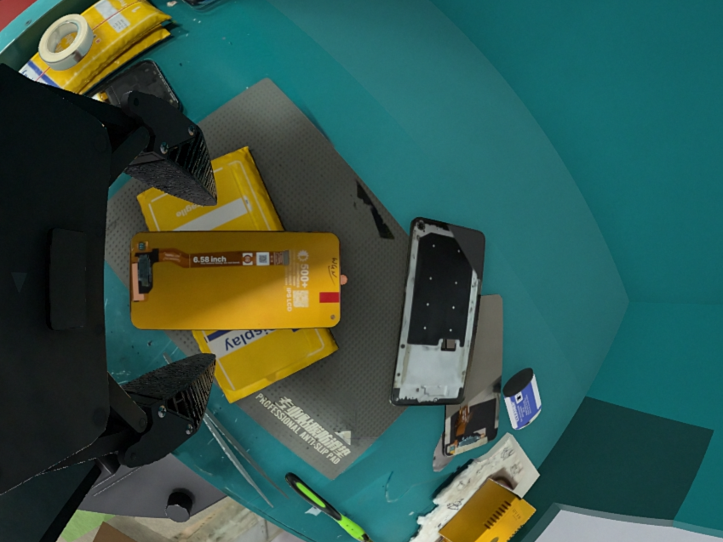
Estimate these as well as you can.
Verify: the white foam sheet at column 502, row 471 has smaller depth from the camera than the phone screen at column 164, row 283.
Nope
checking depth order, the surface at column 8, row 241 or the white tape roll at column 75, row 25 nearer the camera?
surface at column 8, row 241
Checking: how far is the surface at column 476, row 286 from my camera right now in cm?
28.8
